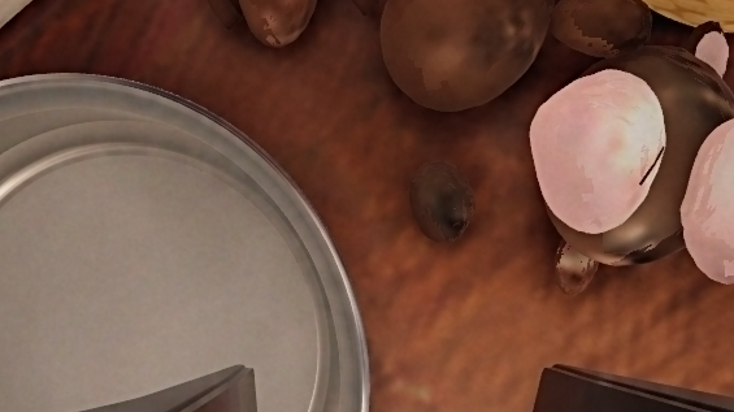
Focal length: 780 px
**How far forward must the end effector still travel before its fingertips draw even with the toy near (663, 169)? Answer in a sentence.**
The approach-axis offset between the TCP and the toy near (663, 169) is 24mm.

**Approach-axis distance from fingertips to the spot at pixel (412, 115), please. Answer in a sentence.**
Looking down the gripper's axis, the fingertips are behind the spot at pixel (412, 115) by 56mm.

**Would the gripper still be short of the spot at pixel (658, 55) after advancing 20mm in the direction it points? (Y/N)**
Y

